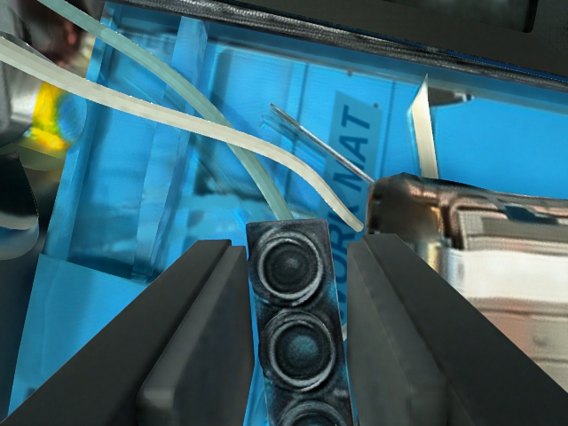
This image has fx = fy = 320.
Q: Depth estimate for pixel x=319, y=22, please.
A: 11.4 centimeters
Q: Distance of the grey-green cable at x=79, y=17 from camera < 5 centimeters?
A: no
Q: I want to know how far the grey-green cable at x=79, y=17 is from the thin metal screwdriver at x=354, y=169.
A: 11.1 centimeters
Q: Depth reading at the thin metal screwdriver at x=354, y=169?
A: 12.3 centimeters
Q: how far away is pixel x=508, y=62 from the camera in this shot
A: 10.8 centimeters
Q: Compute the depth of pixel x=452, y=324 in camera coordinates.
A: 3.1 centimeters
